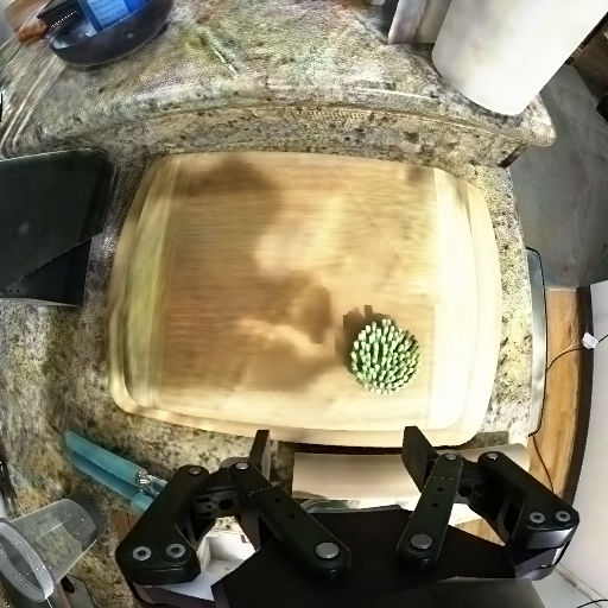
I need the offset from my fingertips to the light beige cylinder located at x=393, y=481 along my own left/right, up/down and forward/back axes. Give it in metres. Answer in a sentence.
It's 0.067 metres to the right, 0.097 metres down and 0.087 metres forward.
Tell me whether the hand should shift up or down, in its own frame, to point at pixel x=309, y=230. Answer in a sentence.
To aim directly at pixel x=309, y=230, the end effector must shift, in its own frame, up.
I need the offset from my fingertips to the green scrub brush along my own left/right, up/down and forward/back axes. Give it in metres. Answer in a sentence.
It's 0.053 metres to the right, 0.033 metres up and 0.083 metres forward.
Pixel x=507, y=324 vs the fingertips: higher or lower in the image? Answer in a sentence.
Pixel x=507, y=324 is higher in the image.
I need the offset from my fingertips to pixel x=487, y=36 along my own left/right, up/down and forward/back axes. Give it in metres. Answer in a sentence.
It's 0.137 metres to the right, 0.303 metres up and 0.006 metres forward.
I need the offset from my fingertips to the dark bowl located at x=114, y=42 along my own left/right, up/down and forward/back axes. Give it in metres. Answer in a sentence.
It's 0.227 metres to the left, 0.362 metres up and 0.056 metres forward.
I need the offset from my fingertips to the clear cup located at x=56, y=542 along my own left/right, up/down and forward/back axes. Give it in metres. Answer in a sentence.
It's 0.291 metres to the left, 0.186 metres down and 0.015 metres forward.
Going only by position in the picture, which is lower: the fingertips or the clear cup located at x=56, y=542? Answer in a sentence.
The clear cup located at x=56, y=542 is lower in the picture.
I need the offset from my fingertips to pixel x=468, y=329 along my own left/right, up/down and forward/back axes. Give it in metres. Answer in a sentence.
It's 0.151 metres to the right, 0.045 metres up and 0.126 metres forward.
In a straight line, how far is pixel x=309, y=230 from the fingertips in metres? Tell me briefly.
About 0.202 metres from pixel x=309, y=230.
